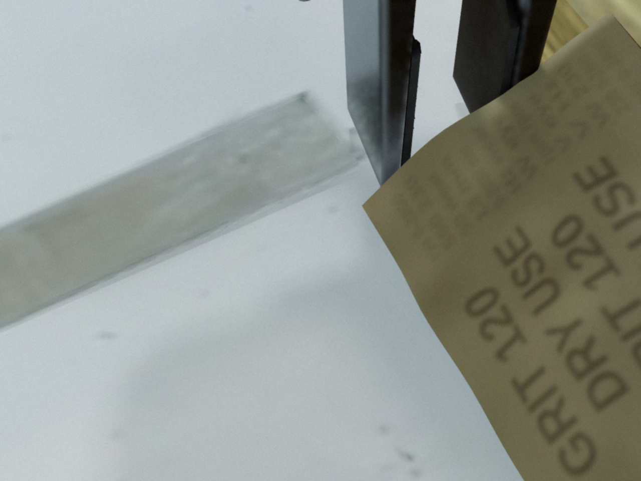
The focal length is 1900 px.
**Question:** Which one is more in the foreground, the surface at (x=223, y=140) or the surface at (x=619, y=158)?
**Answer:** the surface at (x=619, y=158)

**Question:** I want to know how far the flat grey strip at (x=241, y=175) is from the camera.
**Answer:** around 17.1 in

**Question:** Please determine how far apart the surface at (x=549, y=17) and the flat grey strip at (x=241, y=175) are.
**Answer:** around 3.3 in

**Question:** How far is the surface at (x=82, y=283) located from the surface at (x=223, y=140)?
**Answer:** around 2.1 in

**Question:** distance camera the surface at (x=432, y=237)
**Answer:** around 15.8 in

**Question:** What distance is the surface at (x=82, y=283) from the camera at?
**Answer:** around 16.3 in

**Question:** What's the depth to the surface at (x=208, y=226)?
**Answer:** around 16.7 in

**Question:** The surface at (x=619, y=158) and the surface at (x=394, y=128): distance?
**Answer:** around 2.1 in

